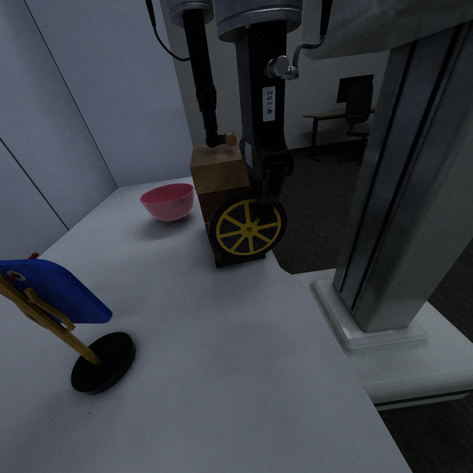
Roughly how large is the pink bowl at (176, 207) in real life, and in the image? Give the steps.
Real span ≈ 13.3 cm
Edges: (141, 203), (193, 203)
Span in the image = 193 - 141 = 52 px
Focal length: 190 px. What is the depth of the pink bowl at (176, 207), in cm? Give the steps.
Depth = focal length · real span / span in the image = 190 · 13.3 / 52 = 48.6 cm
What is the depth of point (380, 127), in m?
0.431
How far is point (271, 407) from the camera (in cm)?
19.5
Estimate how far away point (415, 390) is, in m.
0.540
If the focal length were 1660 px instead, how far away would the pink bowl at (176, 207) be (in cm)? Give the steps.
Depth = focal length · real span / span in the image = 1660 · 13.3 / 52 = 424.6 cm
